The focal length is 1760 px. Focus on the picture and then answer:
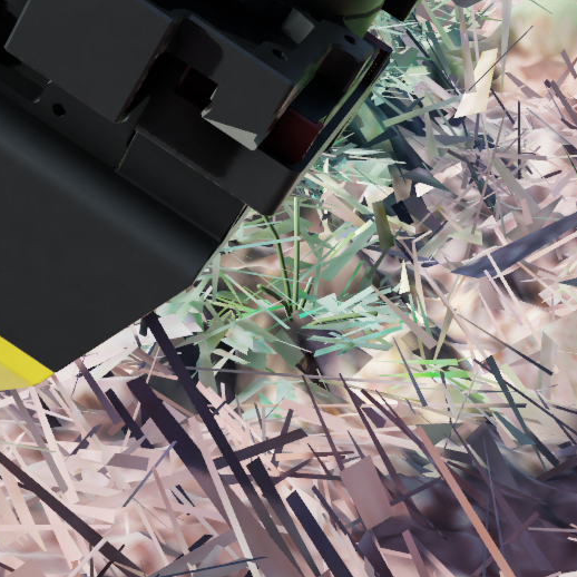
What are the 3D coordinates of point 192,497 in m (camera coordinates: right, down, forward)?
(-0.020, 0.044, 0.374)

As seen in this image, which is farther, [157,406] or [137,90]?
[157,406]

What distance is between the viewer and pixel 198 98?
9.96 inches

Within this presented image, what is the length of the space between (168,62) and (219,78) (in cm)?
1.1

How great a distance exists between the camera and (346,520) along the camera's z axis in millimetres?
373

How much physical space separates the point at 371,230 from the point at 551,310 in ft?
0.184

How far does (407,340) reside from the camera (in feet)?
1.472

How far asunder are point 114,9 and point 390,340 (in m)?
0.227

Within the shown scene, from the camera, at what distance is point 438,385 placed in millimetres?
443

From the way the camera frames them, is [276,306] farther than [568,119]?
No

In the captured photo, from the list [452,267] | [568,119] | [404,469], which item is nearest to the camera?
[404,469]

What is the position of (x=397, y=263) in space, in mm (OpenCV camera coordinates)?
(30, -7, 495)

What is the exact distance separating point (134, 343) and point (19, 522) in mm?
63

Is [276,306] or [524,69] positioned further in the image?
[524,69]

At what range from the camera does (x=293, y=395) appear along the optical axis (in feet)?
1.408

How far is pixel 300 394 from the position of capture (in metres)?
0.433

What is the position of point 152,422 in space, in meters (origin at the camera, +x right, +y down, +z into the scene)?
(-0.031, 0.031, 0.403)

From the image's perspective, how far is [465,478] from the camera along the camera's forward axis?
40.1 cm

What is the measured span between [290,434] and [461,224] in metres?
0.192

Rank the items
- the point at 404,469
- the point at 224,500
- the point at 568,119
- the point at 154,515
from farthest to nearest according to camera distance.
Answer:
the point at 568,119, the point at 404,469, the point at 154,515, the point at 224,500

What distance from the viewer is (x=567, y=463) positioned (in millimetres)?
411

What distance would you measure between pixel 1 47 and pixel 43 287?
0.038 m

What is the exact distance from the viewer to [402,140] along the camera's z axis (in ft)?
1.845
